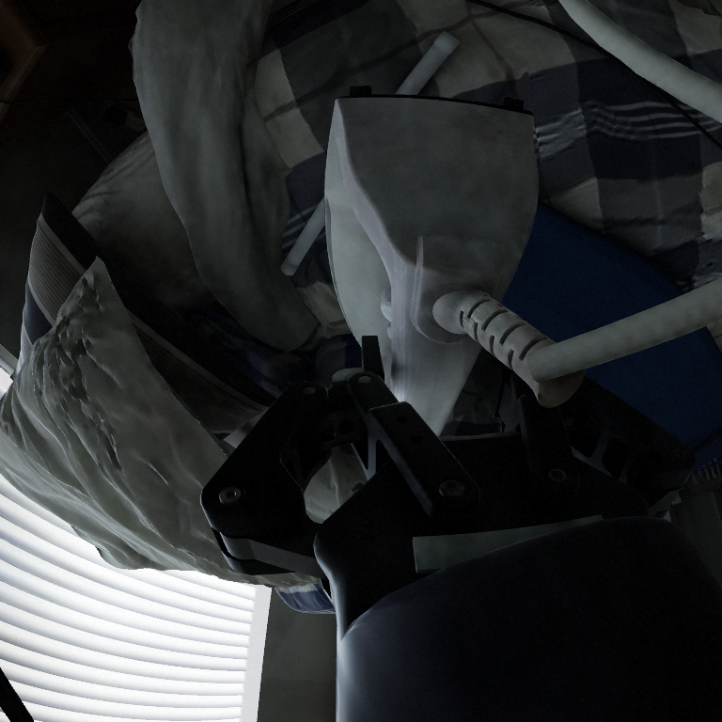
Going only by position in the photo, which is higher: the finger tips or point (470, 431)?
the finger tips
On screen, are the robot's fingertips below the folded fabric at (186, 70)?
yes
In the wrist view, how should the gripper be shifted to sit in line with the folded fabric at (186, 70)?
21.5 cm to the left, 22.3 cm up
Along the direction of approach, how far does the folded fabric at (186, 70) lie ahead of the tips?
24.7 cm
